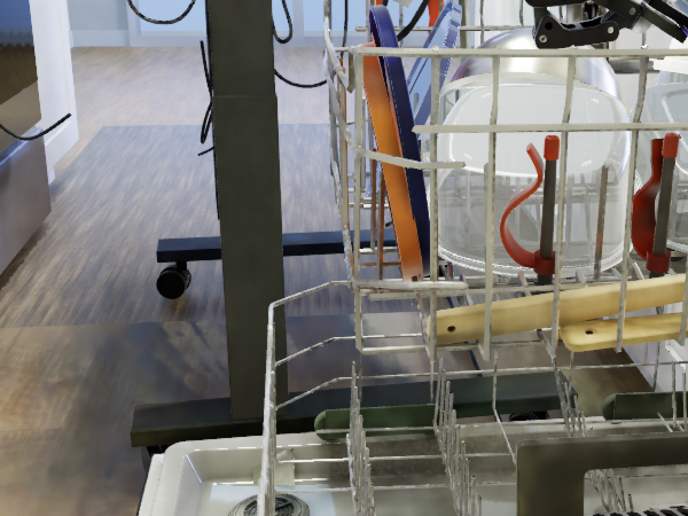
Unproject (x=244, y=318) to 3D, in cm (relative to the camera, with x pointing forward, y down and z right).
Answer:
(138.7, 8.1, -13.0)

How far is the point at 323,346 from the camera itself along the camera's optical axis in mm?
1917

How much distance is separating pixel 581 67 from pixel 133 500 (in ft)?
2.975

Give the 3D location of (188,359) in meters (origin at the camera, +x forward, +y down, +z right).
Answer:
(1.883, 0.183, -0.276)

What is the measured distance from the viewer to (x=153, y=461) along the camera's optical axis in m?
1.195

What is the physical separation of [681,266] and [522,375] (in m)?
0.744

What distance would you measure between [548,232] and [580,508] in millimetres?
188

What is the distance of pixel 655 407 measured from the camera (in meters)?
1.153

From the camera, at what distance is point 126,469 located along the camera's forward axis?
1533 mm

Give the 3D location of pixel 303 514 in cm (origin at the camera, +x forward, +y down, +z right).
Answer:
(107.8, 26.8, -4.1)

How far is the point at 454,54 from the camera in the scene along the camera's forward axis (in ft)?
1.743

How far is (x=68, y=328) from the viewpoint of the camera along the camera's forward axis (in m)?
2.030

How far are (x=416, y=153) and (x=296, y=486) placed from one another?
62.4cm

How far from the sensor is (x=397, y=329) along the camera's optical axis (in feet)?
6.503

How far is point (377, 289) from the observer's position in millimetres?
705

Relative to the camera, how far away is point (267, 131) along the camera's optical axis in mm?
1306
